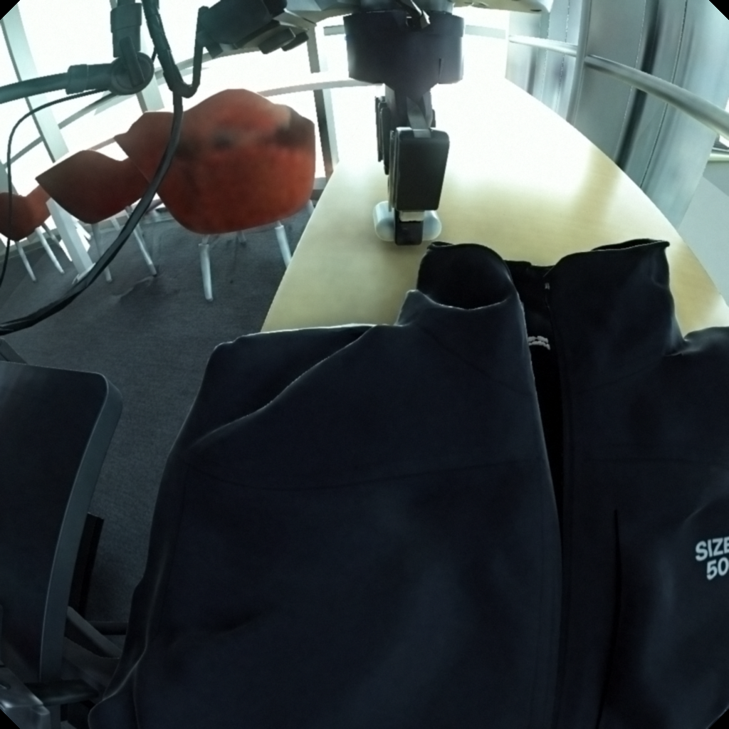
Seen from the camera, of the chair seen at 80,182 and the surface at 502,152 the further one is the chair seen at 80,182.
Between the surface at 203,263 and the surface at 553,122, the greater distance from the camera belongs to the surface at 203,263.
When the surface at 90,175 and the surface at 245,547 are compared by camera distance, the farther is the surface at 90,175.
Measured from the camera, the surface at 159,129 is 704mm away.
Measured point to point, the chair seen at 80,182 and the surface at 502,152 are 1478mm apart.
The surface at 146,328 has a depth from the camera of 1245mm.
